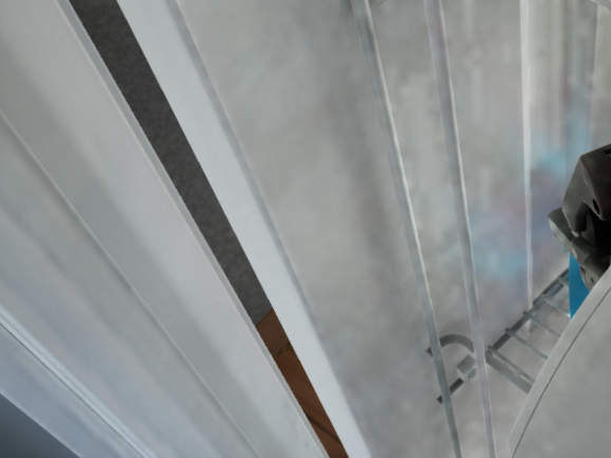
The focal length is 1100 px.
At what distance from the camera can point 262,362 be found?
0.536m

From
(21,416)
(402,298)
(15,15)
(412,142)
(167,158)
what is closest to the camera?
(15,15)

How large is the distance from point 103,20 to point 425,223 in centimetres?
144.8

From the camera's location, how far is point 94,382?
0.405 m

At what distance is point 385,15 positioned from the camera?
0.313 m

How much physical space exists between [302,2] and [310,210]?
87 millimetres

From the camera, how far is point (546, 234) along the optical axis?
1.803 ft

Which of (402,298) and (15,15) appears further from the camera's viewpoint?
(402,298)

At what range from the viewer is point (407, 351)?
1.611 ft

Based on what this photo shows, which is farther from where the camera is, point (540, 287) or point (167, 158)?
point (167, 158)

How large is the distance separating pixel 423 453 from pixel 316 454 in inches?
3.37

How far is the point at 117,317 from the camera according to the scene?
1.290 feet

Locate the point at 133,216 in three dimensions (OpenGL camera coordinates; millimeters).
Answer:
(-61, 4, -389)

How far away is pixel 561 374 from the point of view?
0.877ft

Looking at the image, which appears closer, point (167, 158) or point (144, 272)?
point (144, 272)

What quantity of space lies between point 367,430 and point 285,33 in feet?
0.908

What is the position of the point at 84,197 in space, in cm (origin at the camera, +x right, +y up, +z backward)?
(-7.2, 1.0, -36.2)

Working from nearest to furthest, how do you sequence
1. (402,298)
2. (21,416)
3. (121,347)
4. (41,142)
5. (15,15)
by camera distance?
(15,15) → (41,142) → (121,347) → (402,298) → (21,416)

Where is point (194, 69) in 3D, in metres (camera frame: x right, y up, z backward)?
(-0.028, 0.040, -0.274)

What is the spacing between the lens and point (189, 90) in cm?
29.6

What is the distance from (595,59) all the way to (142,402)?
0.228 meters

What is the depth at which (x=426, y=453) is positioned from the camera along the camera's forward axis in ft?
1.998

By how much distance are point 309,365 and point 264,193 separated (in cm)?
17.8
